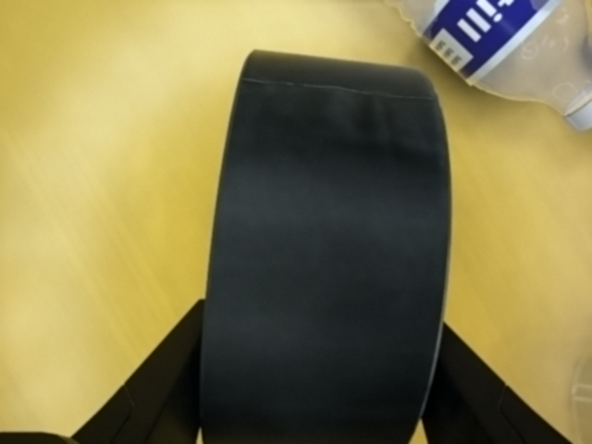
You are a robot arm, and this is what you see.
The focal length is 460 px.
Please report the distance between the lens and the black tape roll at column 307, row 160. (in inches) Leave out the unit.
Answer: 3.8
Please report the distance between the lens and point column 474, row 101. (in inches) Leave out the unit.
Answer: 10.1
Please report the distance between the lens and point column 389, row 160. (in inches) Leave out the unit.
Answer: 3.9
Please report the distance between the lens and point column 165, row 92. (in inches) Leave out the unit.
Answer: 9.8
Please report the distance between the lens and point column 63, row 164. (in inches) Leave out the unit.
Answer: 9.7
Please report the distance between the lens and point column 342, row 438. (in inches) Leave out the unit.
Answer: 4.2
